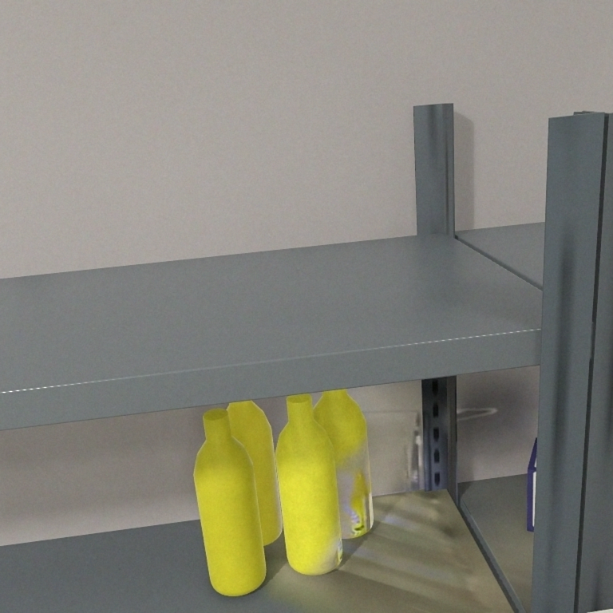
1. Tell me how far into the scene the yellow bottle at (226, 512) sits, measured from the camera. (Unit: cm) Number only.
73.5
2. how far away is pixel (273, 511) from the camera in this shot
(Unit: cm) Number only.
85.3
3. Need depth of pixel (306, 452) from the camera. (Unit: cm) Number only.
74.7
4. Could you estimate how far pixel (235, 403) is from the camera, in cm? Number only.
81.2
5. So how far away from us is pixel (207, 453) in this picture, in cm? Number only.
73.1
